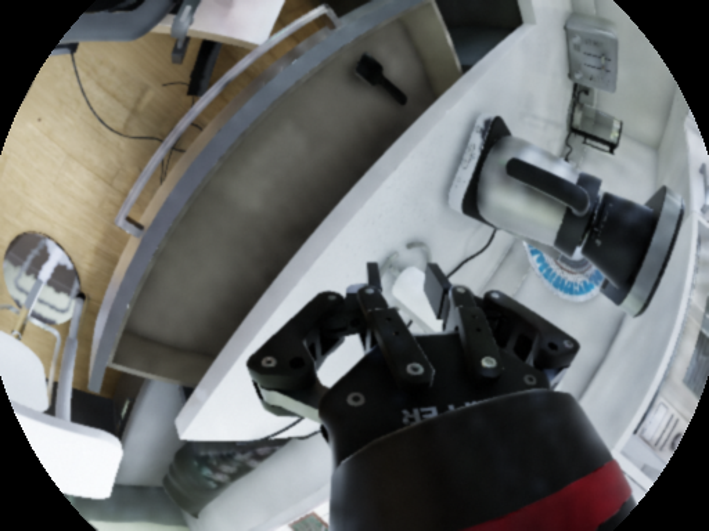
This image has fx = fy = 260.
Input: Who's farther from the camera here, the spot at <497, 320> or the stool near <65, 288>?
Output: The stool near <65, 288>, it's more distant.
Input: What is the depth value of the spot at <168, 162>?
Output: 76.5cm or so.
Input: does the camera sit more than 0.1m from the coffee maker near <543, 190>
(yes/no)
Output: yes
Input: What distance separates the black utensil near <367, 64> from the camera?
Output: Roughly 32.9cm.
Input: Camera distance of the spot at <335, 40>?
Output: Approximately 19.5cm.
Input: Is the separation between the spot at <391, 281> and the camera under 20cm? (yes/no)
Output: no
